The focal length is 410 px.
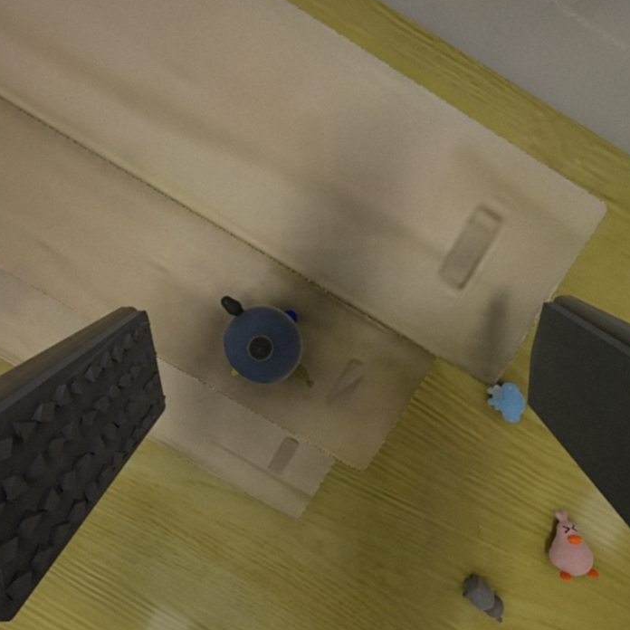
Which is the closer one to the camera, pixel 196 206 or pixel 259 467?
pixel 196 206

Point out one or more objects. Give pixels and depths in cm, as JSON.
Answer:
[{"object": "grey figurine", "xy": [493, 604], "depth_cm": 28.3}, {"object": "small pink duck figurine", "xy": [568, 543], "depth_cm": 27.3}, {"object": "light blue figurine", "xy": [510, 395], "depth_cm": 25.9}]

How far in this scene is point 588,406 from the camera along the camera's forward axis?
0.067 meters

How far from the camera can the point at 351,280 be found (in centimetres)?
11.5

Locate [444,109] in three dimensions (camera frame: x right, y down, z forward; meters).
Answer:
(0.036, -0.056, 0.112)

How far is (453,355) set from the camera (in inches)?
4.59

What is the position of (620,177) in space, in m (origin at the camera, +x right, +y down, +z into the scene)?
(0.206, -0.092, 0.271)

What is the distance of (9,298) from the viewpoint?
0.236 metres

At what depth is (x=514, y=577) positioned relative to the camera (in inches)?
11.58

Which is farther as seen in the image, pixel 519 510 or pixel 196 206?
pixel 519 510

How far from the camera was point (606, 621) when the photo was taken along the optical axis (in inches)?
11.63

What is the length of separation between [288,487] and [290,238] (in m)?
0.180

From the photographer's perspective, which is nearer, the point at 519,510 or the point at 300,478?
the point at 300,478

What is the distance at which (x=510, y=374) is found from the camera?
0.928ft

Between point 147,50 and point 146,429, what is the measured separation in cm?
9.9

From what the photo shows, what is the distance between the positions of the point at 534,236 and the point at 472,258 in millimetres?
18

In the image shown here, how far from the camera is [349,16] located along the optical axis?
26.8cm

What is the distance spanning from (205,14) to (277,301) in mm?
100
